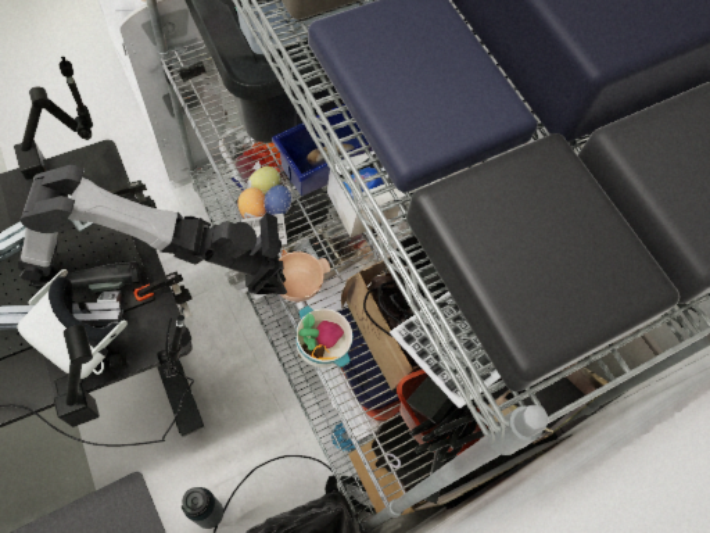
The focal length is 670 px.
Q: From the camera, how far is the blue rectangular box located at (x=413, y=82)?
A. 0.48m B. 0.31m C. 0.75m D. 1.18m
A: C. 0.75m
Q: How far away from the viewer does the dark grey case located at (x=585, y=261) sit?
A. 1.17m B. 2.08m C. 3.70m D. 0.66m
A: D. 0.66m
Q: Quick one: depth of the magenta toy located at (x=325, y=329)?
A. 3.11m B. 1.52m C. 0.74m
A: B. 1.52m
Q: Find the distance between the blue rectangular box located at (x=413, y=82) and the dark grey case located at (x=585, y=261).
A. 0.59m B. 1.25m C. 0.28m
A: C. 0.28m
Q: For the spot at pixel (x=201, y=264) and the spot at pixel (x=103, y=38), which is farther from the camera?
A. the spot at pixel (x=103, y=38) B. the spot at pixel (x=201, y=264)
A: A. the spot at pixel (x=103, y=38)
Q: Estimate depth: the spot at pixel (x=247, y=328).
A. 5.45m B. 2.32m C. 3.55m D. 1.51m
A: B. 2.32m
